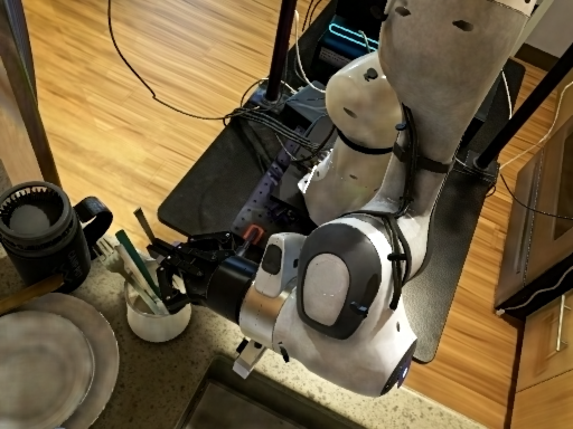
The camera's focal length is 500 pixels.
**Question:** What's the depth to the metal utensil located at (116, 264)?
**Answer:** The depth is 70.5 cm.

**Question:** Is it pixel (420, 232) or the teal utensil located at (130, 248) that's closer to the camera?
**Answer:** Pretty sure it's pixel (420, 232).

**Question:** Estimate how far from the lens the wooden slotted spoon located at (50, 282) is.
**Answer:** 71.3 cm or so.

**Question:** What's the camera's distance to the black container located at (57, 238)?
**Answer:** Roughly 67.4 cm.

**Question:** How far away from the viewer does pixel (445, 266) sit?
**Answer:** 104.6 cm or so.

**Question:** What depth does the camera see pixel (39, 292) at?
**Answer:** 70.6 cm, roughly.

